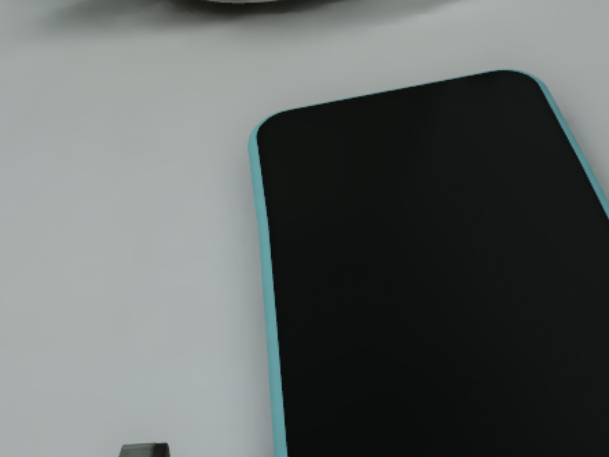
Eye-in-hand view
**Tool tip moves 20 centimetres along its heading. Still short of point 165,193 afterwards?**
no

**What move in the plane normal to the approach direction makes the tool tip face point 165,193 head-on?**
left 5.1 centimetres; up 2.5 centimetres

